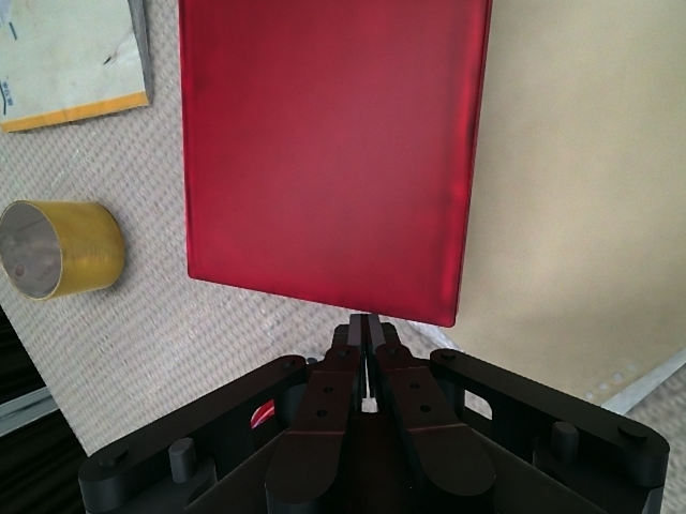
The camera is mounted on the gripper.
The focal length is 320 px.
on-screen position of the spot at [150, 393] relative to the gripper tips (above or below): below
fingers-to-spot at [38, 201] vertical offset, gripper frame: up 6 centimeters
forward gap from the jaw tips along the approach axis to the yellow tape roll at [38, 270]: 17 centimeters
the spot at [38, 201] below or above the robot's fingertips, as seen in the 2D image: above
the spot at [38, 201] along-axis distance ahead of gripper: 14 centimeters
